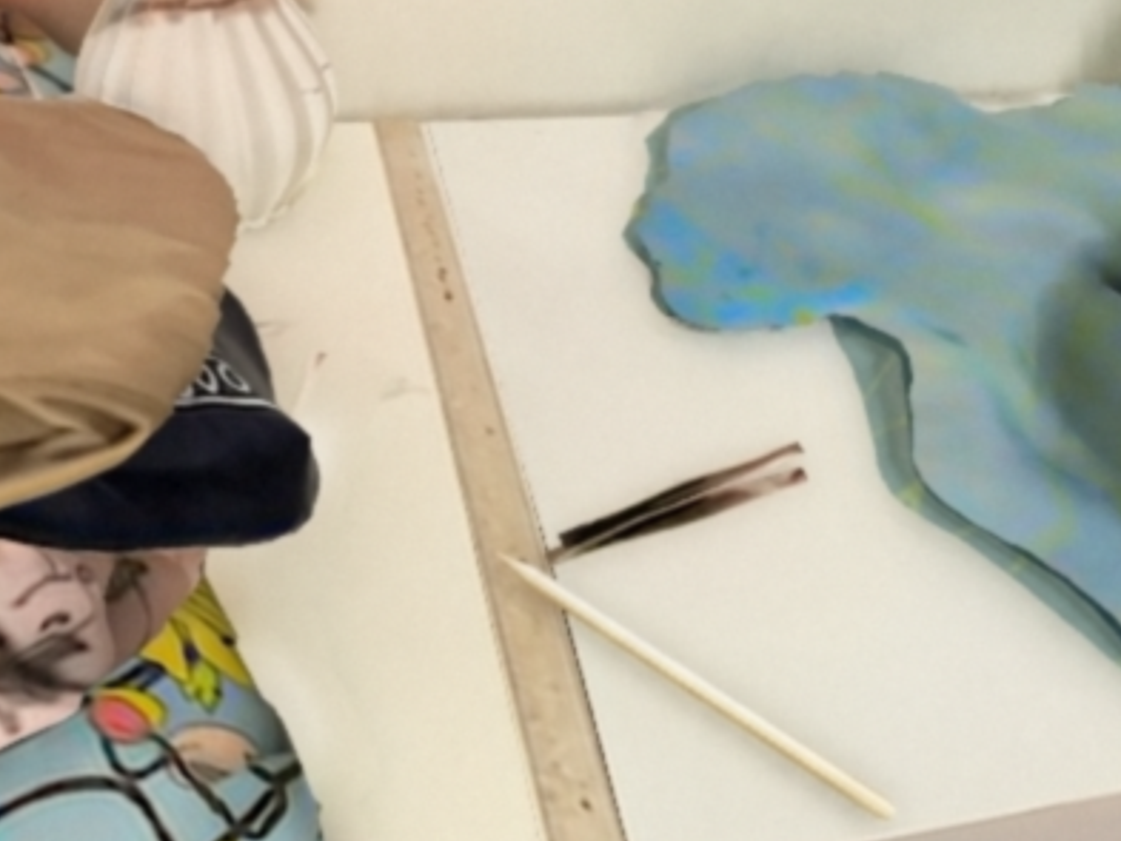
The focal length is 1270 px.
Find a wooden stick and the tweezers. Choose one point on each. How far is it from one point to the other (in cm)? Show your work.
Wooden stick: at (877, 799), depth ≈ 29.7 cm
Tweezers: at (680, 508), depth ≈ 36.4 cm
Difference in the image plane ≈ 7.6 cm
Depth difference = 36.4 − 29.7 = 6.7 cm
Distance = √(difference in the image plane² + depth difference²) = √(7.6² + 6.7²) = 10.1 cm
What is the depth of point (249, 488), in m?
0.28
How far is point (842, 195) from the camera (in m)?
0.46
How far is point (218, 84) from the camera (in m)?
0.39
